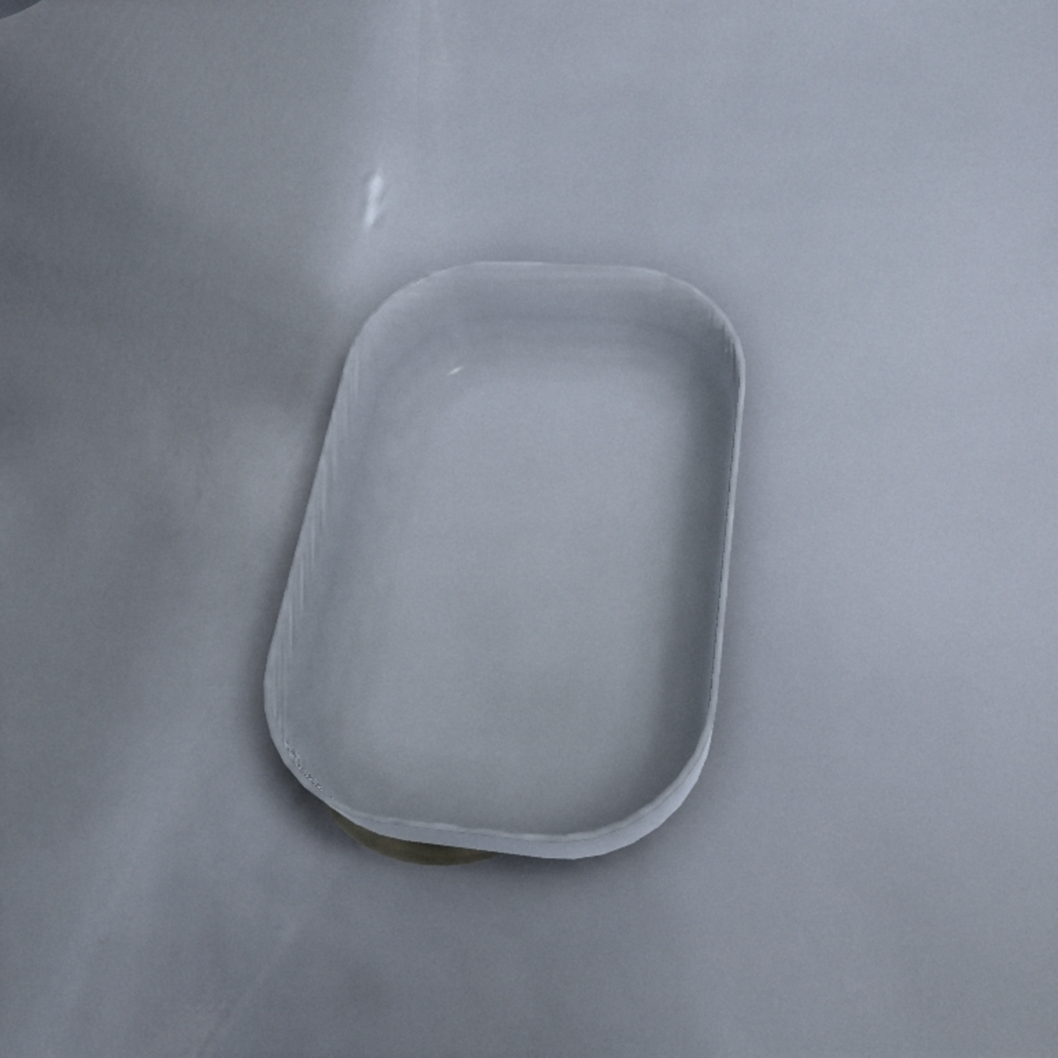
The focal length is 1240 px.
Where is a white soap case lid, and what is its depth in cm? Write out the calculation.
Pixel: (470, 555)
Edges: (301, 525), (728, 579)
Size in pixels = √((728 - 301)² + (579 - 525)²) = 430 px
Actual size ≈ 8.3 cm
Distance from the camera = focal length × actual size / size in pixels = 1240 × 8.3 / 430 = 23.9 cm
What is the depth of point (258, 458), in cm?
25.1
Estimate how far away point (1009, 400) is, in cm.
24.9
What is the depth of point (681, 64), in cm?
29.3
